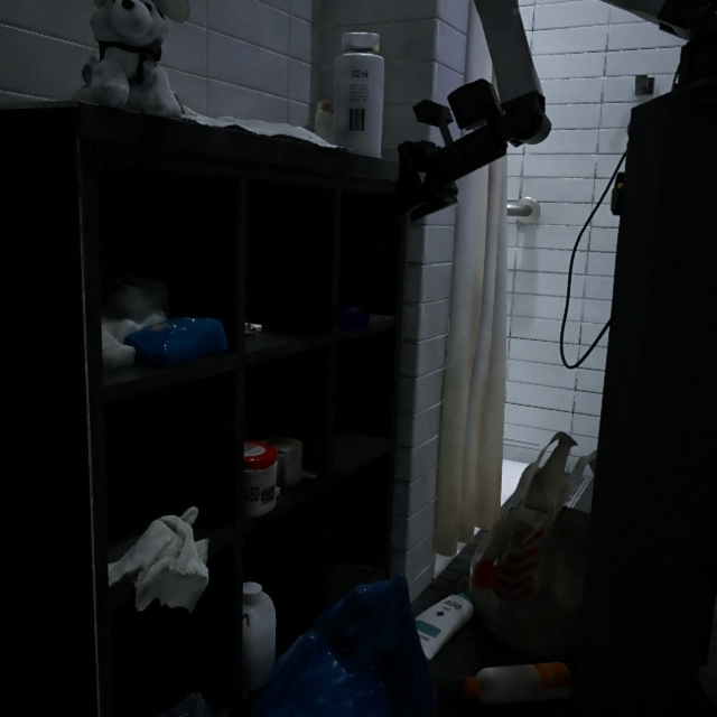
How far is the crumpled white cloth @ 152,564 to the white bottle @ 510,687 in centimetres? 69 centimetres
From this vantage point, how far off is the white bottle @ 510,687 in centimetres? 126 centimetres
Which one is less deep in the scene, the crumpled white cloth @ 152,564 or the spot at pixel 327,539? The crumpled white cloth @ 152,564
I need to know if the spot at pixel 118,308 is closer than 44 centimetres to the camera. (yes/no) No
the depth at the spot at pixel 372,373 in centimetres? 149 centimetres
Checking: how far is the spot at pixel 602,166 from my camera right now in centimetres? 227 centimetres
